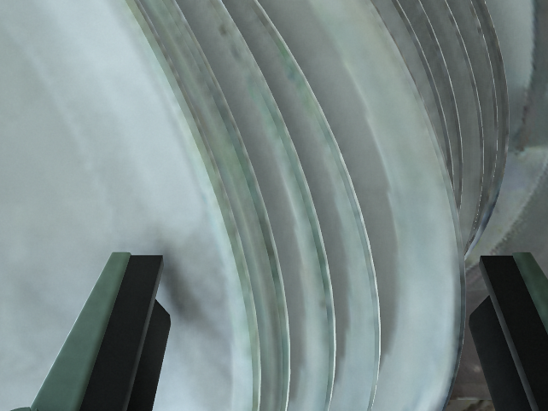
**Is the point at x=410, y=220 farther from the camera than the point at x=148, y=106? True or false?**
true

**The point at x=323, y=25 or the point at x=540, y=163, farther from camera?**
point at x=540, y=163

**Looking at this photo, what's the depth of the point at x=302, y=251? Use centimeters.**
16.2

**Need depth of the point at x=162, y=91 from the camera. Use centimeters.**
13.0

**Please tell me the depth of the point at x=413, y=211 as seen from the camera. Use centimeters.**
18.3

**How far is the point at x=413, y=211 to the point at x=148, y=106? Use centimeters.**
7.8

